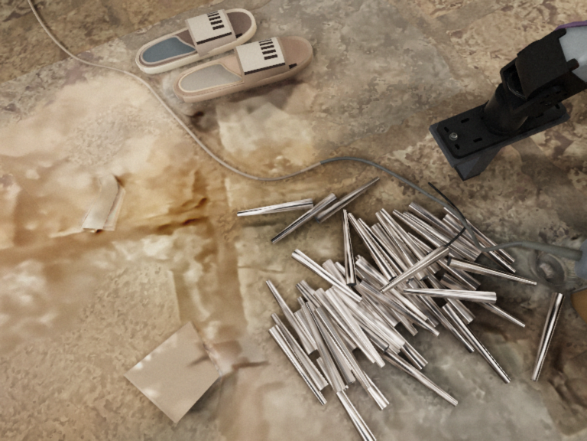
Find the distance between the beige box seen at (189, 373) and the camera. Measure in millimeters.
757 millimetres.
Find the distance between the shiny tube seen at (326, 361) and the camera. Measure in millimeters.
720 millimetres.
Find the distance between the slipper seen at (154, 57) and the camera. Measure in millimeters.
1019 millimetres.
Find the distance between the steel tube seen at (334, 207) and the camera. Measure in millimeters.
839 millimetres.
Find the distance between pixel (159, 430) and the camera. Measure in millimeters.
733 millimetres.
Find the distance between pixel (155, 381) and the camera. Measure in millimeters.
751 millimetres.
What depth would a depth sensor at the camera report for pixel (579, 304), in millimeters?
Somewhere near 723 millimetres.
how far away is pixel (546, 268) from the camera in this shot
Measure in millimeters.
Roughly 814 millimetres.
